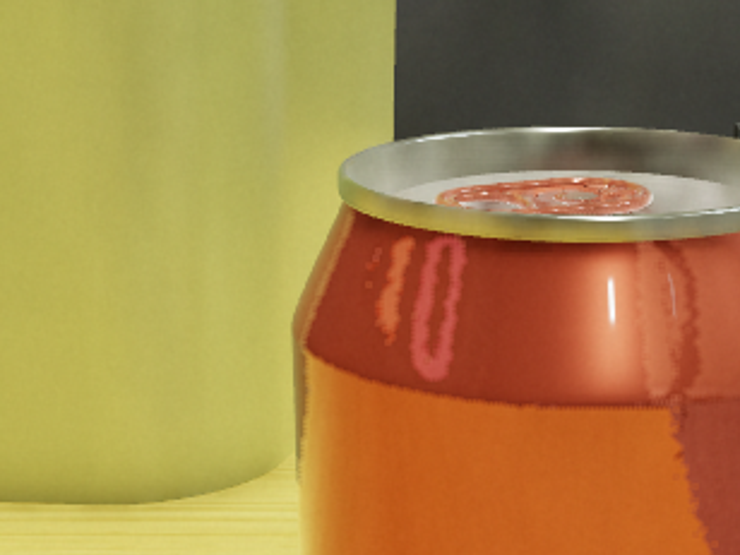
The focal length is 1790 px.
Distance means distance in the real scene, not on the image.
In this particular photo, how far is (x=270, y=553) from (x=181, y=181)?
8.4 centimetres

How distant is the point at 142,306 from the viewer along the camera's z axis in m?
0.404

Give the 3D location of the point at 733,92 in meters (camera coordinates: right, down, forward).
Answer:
(0.269, -0.137, 1.320)

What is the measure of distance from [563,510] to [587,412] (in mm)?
10

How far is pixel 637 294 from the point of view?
0.172m

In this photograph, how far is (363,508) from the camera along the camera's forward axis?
184mm

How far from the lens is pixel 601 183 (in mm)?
203

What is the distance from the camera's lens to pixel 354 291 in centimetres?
18.5

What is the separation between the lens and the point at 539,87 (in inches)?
51.04

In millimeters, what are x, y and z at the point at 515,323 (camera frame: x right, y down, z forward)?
(14, 4, 173)

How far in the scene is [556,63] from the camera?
1295mm

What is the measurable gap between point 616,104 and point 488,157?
110.5cm

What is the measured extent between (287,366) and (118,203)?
66mm

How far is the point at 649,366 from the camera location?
6.72 inches

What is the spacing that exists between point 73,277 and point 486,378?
242 millimetres

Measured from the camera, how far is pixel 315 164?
450 millimetres

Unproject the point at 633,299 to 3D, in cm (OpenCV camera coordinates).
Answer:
(2.5, 0.2, 17.2)
